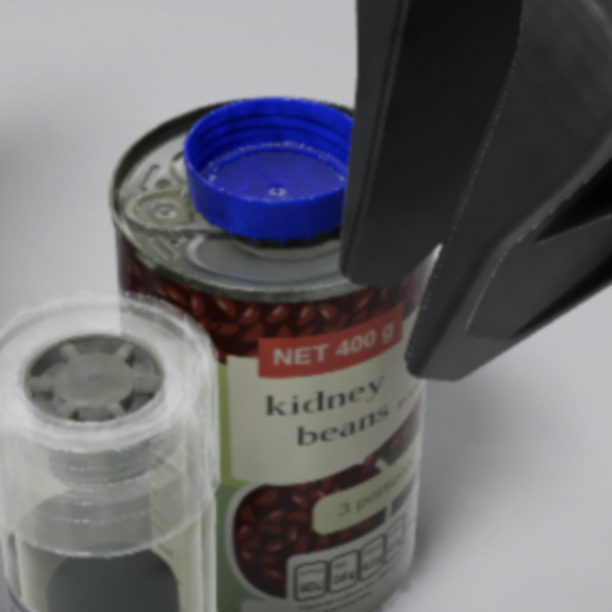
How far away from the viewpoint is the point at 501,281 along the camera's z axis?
25.2 cm

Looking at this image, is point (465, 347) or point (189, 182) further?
point (189, 182)

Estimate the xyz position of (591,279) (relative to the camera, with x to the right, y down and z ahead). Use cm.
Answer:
(3.6, -0.3, 26.5)

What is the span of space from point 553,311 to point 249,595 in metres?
0.240

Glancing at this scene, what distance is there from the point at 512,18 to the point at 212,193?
20.6 cm

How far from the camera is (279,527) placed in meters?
0.478

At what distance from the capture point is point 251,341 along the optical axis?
0.443 metres

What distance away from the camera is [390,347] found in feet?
1.501

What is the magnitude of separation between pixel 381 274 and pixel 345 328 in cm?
16.6

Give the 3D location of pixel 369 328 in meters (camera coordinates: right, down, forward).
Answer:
(0.014, 0.005, 0.449)

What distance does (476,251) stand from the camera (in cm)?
23.8

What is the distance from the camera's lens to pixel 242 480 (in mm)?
469

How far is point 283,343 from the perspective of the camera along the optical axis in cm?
44.3

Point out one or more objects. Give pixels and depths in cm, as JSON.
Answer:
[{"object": "blue cap", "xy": [266, 138], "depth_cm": 47.9}]

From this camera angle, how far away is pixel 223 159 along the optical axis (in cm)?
47.5

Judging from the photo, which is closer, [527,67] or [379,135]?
[527,67]

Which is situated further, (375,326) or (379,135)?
(375,326)
